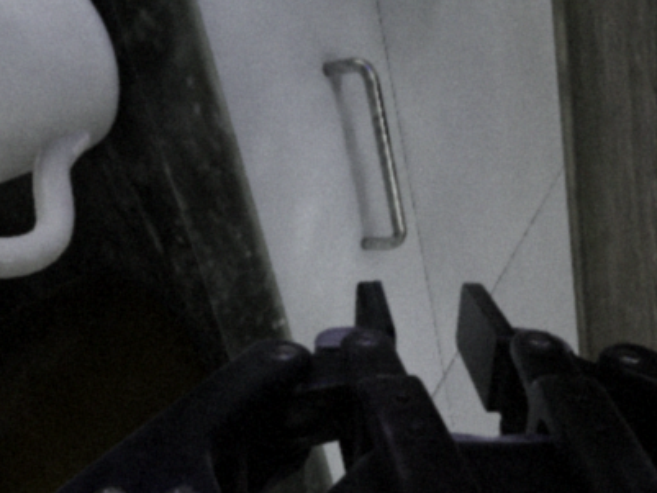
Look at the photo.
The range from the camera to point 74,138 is 179 mm.
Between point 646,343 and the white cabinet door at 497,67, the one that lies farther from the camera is point 646,343.
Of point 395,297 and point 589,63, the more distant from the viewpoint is point 589,63.
